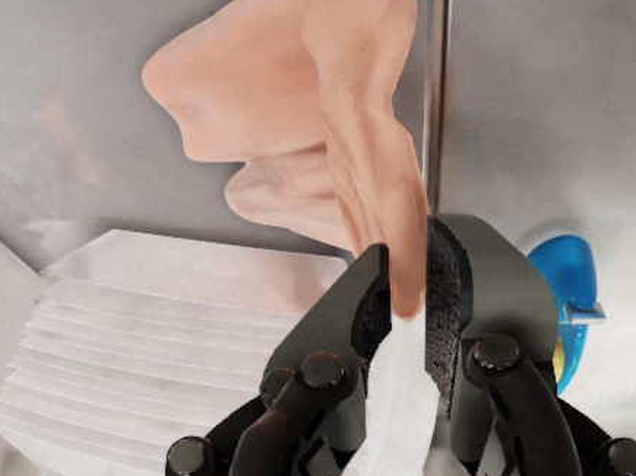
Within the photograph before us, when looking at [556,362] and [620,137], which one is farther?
[556,362]

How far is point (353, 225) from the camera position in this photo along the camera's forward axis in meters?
0.165

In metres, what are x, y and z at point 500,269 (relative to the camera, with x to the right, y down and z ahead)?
(0.034, 0.006, 0.081)

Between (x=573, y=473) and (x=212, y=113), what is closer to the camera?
(x=573, y=473)

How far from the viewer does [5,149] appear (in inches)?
9.24

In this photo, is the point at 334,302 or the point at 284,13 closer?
the point at 334,302

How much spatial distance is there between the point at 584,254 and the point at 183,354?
0.685ft

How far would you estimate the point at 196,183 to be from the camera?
23.7 cm

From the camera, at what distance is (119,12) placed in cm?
17.7

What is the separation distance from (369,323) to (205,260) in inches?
6.24

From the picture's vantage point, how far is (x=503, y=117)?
0.194m

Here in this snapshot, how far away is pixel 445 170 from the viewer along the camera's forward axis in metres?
0.217

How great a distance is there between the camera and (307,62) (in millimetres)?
174

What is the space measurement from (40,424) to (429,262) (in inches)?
7.67

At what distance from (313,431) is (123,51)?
0.188 metres

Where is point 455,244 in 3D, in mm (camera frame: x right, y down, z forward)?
(27, 1, 88)

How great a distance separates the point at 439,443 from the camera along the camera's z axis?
368 millimetres
